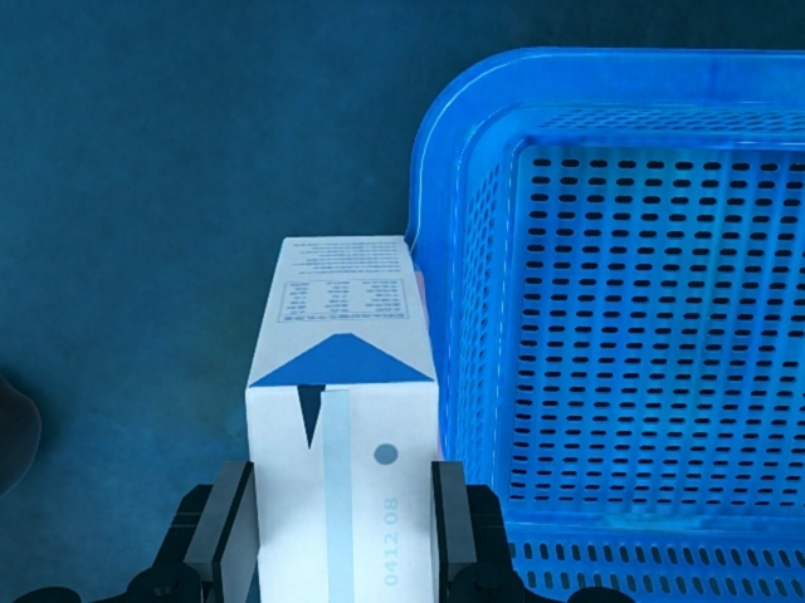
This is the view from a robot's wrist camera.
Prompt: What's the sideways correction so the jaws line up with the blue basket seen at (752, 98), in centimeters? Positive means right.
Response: 11.6

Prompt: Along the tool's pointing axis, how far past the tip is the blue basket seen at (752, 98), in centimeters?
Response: 9.9

